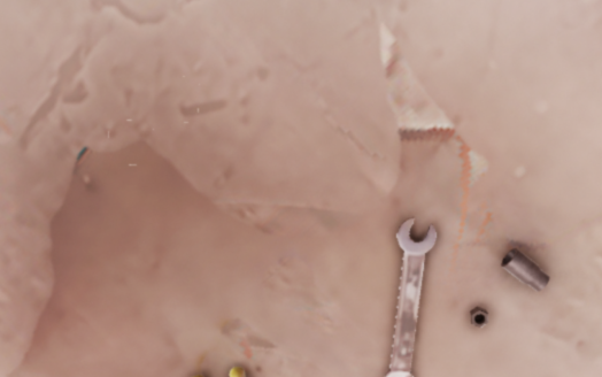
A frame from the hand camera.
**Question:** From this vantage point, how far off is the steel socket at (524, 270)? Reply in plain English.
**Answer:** 52.0cm, roughly.

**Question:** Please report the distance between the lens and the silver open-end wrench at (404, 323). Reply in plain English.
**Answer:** That's 55.3cm.

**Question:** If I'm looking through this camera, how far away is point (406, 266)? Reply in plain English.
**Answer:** Point (406, 266) sits about 54.5cm away.

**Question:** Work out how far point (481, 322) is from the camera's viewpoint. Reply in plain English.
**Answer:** Around 54.3cm.

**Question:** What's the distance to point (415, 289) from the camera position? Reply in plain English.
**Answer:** Looks like 54.7cm.

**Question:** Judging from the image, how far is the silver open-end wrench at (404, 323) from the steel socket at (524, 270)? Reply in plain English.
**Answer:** That's roughly 11.3cm.

